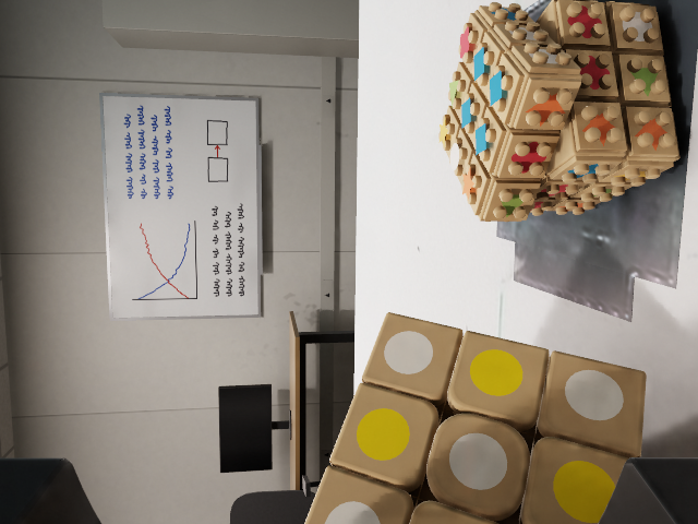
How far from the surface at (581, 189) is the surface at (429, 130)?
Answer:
0.285 metres
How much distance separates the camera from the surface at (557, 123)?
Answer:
0.182 metres
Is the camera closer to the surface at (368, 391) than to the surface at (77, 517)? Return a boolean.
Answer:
false
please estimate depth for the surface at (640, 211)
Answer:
0.213 metres
